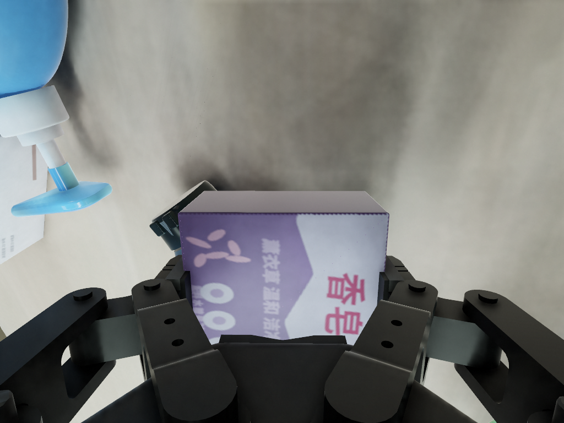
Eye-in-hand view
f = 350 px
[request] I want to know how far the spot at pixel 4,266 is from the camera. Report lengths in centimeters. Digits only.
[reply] 35.6
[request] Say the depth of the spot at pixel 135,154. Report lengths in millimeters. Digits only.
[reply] 213
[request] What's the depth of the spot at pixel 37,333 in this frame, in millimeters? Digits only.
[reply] 85
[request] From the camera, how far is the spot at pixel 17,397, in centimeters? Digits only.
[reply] 7.3
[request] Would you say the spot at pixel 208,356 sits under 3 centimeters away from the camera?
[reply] no
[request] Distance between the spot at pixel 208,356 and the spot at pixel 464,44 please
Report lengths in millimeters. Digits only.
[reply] 134
